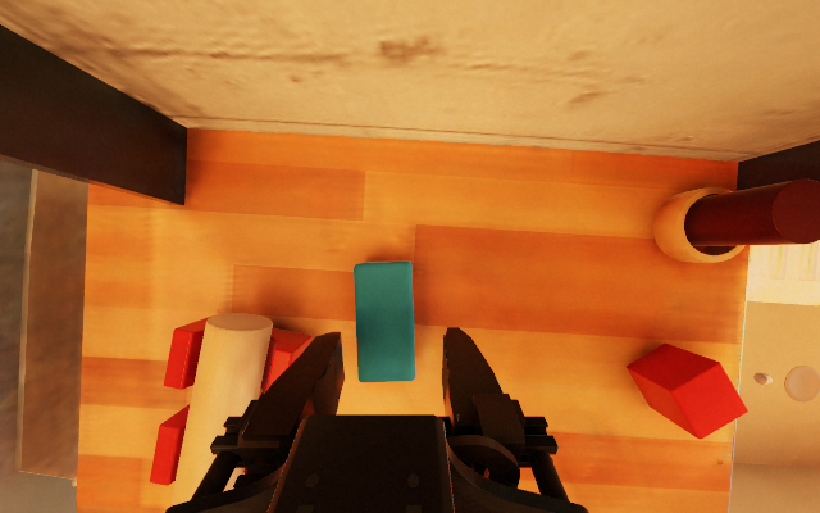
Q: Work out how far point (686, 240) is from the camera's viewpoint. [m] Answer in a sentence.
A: I'd say 0.154 m.
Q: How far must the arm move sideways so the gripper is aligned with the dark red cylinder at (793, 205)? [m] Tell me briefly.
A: Best guess: 0.167 m to the right.
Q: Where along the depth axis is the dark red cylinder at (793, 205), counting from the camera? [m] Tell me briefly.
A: Looks like 0.119 m.
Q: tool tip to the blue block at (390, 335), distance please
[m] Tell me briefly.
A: About 0.015 m straight-line.
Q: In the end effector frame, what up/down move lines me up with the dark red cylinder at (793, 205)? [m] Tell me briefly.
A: 0.059 m up.
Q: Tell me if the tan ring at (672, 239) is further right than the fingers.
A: yes
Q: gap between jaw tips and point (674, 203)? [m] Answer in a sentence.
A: It measures 0.173 m.
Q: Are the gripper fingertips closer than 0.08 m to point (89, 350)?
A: no
